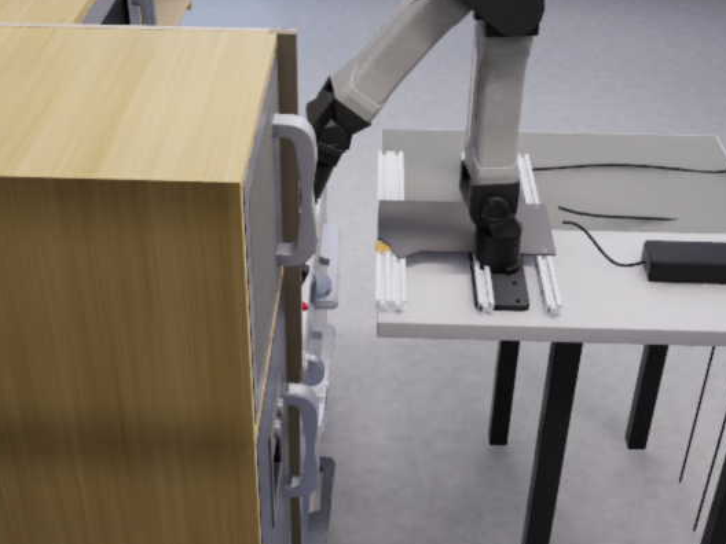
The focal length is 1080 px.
Quick one: depth of the spot at pixel 624,491? Answer in a sentence.
Answer: From the viewpoint of this photo, the spot at pixel 624,491 is 6.7 feet away.
In this picture, how far from the camera is the spot at pixel 360,335? Answer in a sentence.
Answer: The z-distance from the camera to the spot at pixel 360,335 is 7.9 feet.
Find the distance between the spot at pixel 443,375 and the camera. Answer in a sentence.
Answer: Judging by eye, the spot at pixel 443,375 is 7.5 feet from the camera.
